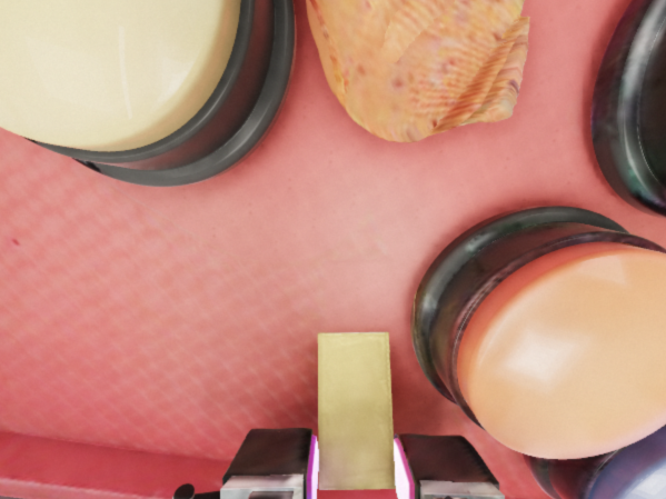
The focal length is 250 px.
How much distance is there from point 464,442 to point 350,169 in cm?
11.3

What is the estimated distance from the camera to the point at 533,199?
0.09 meters

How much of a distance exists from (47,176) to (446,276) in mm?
144

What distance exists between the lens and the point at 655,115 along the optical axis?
7.0 centimetres

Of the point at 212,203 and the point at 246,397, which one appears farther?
the point at 246,397

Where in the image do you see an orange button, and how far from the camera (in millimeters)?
(553,343), 63 millimeters

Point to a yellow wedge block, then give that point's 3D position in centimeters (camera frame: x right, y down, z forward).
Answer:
[355, 380], at (0.9, 5.3, 10.0)

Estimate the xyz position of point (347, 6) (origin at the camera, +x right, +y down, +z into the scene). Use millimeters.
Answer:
(4, -61, 65)

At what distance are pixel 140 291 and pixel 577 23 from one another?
17.6 cm

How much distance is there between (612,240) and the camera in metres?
0.07

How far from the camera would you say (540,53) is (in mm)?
80

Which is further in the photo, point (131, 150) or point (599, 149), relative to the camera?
point (599, 149)

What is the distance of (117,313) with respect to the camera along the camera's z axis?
0.10m

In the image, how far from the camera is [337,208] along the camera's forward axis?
9.2 cm

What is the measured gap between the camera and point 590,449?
2.86 inches

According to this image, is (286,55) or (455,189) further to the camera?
(455,189)

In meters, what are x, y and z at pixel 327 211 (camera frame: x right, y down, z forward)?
(-0.002, -0.014, 0.093)

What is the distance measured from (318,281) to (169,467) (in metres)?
0.12

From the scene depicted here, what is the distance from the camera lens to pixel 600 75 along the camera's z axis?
78 mm
